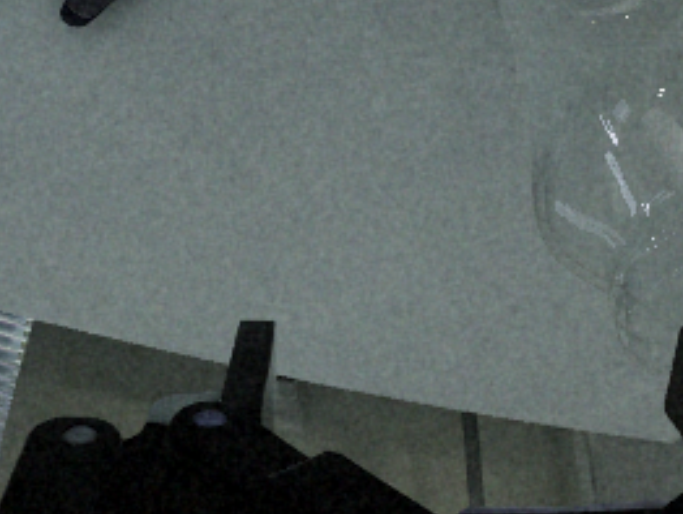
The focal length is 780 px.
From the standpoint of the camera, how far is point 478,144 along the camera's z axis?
358 mm

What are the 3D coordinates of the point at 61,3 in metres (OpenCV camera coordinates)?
(-0.115, -0.104, 0.295)

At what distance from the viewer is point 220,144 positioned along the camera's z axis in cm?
36.0

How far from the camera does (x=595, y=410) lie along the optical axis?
1.894 feet

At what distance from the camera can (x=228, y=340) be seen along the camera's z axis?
1.635ft

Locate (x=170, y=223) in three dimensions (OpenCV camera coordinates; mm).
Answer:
(-90, -18, 406)

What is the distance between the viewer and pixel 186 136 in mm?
356

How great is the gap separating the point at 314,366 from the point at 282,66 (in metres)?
0.252

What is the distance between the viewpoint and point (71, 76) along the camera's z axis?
327mm

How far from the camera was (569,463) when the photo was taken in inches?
42.65

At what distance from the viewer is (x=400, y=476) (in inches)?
38.26

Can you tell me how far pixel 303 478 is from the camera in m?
0.091

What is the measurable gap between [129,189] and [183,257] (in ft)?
0.194

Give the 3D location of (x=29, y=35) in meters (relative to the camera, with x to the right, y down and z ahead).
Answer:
(-0.133, -0.095, 0.307)
